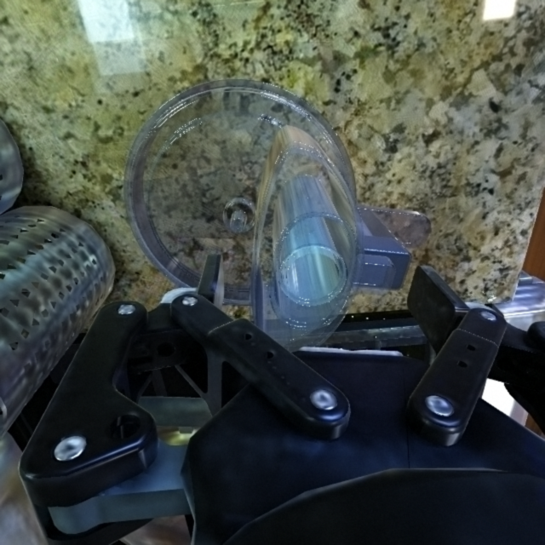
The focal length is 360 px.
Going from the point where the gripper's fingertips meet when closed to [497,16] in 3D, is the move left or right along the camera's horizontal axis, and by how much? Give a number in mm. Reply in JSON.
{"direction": "right", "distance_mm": 150}

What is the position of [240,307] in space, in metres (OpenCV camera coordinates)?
(-0.035, 0.039, 0.396)

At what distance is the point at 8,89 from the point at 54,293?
0.175 metres

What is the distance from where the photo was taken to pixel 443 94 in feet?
0.976

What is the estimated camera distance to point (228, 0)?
0.874 feet

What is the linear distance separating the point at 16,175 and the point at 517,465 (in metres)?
0.380

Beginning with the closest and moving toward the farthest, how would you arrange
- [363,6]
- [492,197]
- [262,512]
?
[262,512]
[363,6]
[492,197]

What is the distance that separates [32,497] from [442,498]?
0.225ft

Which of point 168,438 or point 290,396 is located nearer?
point 290,396

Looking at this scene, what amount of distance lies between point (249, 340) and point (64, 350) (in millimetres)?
253

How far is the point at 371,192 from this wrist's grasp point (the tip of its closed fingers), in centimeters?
19.0

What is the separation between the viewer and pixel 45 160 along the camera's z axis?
320 millimetres

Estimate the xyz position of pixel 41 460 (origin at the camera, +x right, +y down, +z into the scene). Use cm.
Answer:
(-4.2, 3.4, 6.5)

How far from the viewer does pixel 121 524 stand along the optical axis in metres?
0.075

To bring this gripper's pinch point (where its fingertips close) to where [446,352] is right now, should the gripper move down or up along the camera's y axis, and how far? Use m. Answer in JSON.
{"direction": "down", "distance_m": 0.024}

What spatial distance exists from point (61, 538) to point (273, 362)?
5.4 cm

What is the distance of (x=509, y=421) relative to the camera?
8.3cm

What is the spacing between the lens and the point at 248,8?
0.882ft

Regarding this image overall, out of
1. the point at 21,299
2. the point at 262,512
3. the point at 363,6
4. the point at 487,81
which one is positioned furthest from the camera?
the point at 487,81

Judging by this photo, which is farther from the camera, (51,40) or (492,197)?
(492,197)

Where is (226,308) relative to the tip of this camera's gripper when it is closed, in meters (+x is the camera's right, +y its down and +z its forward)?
(-0.072, 0.043, 0.221)

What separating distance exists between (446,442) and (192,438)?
0.175ft

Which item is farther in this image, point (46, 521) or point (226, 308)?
point (226, 308)

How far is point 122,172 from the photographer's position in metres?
0.325

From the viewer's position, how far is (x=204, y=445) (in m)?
0.073

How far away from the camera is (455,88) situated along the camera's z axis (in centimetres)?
29.5

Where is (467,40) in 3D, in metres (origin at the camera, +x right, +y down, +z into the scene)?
(0.152, -0.181, 0.279)
